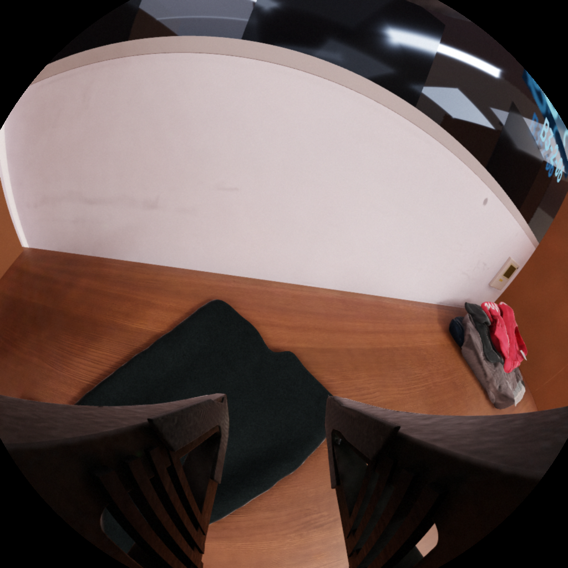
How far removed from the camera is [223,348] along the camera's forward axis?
28.6 cm

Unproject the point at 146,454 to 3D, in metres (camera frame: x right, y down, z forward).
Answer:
(-0.020, 0.024, 0.021)

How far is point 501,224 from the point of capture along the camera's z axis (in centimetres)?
37.8

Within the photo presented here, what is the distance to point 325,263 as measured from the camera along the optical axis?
0.421 meters

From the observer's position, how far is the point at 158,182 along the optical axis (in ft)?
0.900

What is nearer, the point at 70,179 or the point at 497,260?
the point at 70,179

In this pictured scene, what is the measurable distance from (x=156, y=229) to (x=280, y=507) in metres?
0.440

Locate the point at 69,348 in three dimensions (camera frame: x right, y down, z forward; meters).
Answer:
(-0.311, 0.093, 0.206)

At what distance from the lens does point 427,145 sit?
262mm

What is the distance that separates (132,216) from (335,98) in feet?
1.183

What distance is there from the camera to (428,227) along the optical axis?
0.380 m

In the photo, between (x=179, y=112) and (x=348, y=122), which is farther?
(x=348, y=122)

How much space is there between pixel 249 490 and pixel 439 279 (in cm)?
60.5

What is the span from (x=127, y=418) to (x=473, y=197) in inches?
22.22

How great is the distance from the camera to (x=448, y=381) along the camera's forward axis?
0.360 metres

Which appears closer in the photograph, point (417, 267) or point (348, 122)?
point (348, 122)

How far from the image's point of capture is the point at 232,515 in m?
0.142
